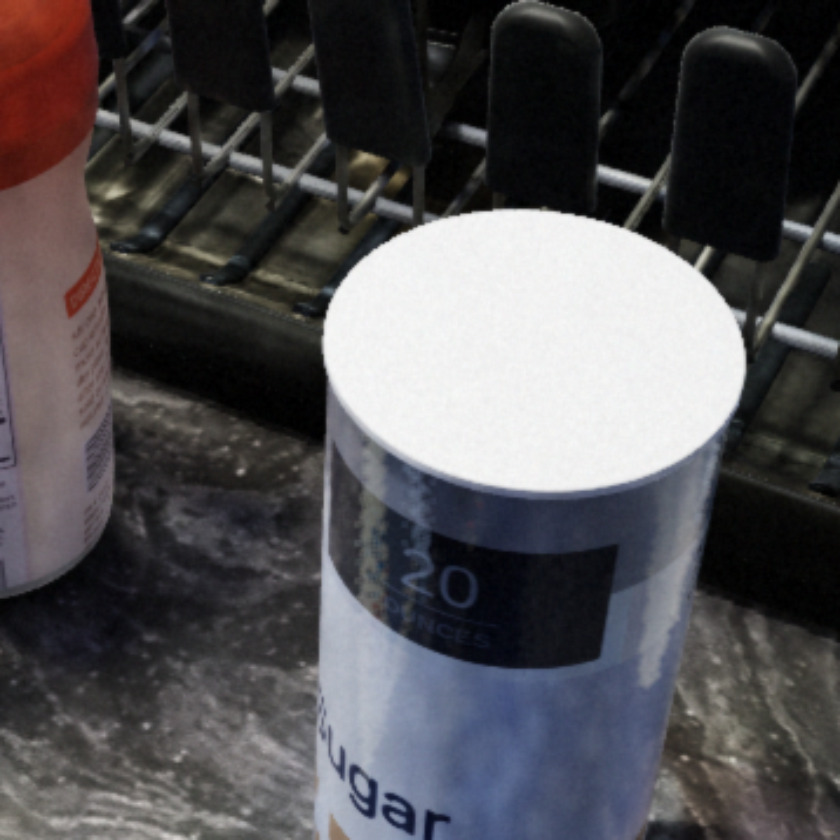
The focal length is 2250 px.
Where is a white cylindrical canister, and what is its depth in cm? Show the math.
Pixel: (498, 390)
Edge pixels: (323, 524), (705, 533)
Size in the image = sqrt((705 - 323)**2 + (533 - 524)**2) = 382 px
Real size ~ 7.1 cm
Distance = focal length * real size / size in the image = 2250 * 7.1 / 382 = 41.8 cm
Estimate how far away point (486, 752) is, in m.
0.433
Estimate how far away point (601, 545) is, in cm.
39.3
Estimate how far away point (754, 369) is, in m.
0.638
